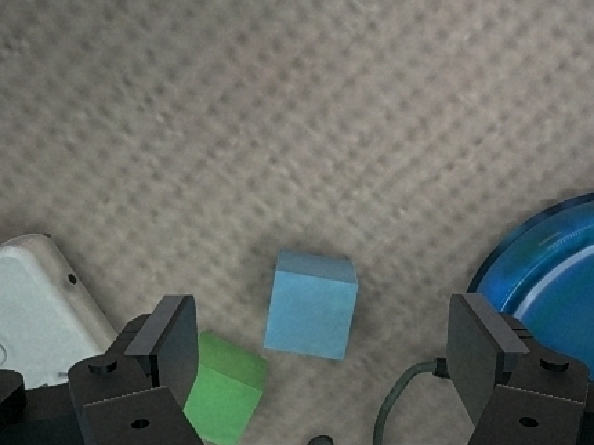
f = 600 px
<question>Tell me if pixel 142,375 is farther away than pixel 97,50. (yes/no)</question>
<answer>no</answer>
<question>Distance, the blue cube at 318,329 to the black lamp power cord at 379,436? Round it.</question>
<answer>approximately 7 cm</answer>
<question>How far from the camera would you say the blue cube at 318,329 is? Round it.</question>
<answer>approximately 25 cm</answer>
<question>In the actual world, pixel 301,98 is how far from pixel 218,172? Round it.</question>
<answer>approximately 5 cm</answer>
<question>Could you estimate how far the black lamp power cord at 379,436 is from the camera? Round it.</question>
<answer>approximately 28 cm</answer>
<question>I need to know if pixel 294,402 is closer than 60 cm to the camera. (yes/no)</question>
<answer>yes</answer>
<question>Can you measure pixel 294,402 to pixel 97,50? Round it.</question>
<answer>approximately 19 cm</answer>
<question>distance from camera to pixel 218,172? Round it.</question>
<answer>approximately 27 cm</answer>
